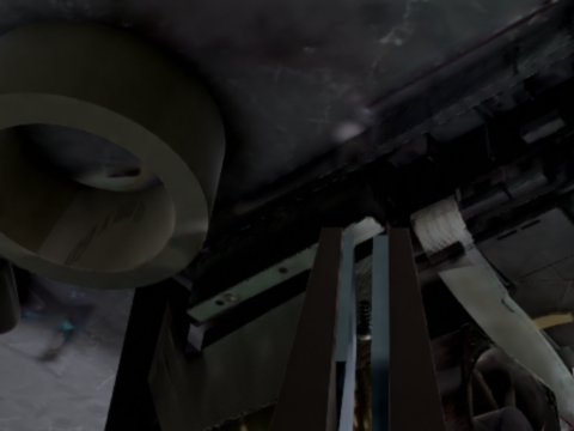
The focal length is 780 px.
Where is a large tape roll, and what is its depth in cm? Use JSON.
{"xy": [146, 246], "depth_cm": 37.6}
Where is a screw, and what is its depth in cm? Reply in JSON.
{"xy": [365, 334], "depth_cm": 16.7}
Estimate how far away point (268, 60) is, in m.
0.349
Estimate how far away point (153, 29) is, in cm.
33.7
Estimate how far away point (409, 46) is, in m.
0.342
